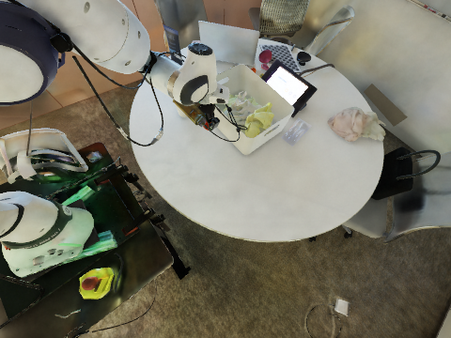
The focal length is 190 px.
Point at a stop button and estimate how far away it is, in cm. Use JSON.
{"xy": [101, 281], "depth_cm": 54.3}
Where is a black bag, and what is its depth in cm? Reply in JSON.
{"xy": [400, 179], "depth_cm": 101.8}
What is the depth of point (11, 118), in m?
1.553
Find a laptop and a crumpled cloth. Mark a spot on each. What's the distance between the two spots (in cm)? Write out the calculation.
Laptop: pixel (226, 46), depth: about 110.9 cm
Crumpled cloth: pixel (346, 126), depth: about 103.8 cm
Offset across the image: about 81.1 cm
Depth offset = 110.9 - 103.8 = 7.1 cm
Straight-line distance = sqrt(offset across the image^2 + depth offset^2) = sqrt(81.1^2 + 7.1^2) = 81.4 cm
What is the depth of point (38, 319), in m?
0.555
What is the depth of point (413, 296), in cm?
141.9
